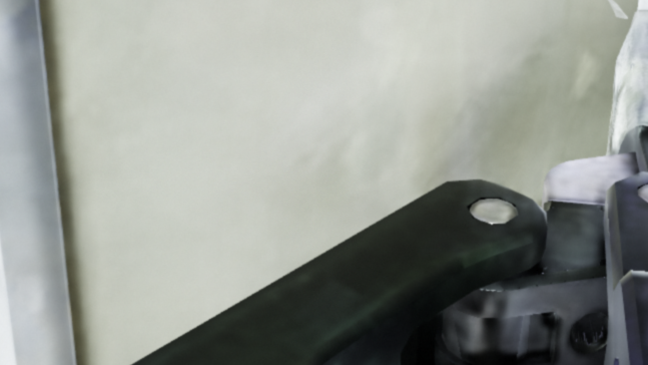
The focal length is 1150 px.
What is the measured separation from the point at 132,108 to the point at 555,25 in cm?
9.1

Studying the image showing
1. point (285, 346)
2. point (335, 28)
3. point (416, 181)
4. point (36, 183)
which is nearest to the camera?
point (285, 346)

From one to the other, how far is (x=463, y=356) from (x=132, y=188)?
0.146ft

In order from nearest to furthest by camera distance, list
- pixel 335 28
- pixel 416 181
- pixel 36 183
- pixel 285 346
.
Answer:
pixel 285 346 → pixel 36 183 → pixel 335 28 → pixel 416 181

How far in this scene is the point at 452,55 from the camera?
0.178 metres

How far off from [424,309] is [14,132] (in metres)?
0.046

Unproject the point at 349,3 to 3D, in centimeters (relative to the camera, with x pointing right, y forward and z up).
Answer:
(0.3, 15.6, 2.4)

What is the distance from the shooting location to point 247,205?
154 mm

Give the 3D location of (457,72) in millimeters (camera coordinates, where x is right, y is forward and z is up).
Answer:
(21, 180, 17)

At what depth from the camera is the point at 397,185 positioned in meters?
0.178

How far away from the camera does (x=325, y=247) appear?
170mm

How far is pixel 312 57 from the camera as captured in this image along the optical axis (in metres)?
0.154

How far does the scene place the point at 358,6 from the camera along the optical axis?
0.516 feet

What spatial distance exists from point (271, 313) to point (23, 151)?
36 millimetres

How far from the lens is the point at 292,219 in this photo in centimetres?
16.2

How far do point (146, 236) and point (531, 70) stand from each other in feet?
0.272

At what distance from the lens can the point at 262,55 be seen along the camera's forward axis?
0.147 metres

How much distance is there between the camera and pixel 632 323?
95 millimetres

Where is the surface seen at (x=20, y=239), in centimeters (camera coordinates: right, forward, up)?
(-3.3, 12.6, -0.6)

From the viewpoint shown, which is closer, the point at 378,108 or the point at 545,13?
the point at 378,108

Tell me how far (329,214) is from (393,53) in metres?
0.025

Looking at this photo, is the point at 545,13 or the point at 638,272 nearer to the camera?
the point at 638,272
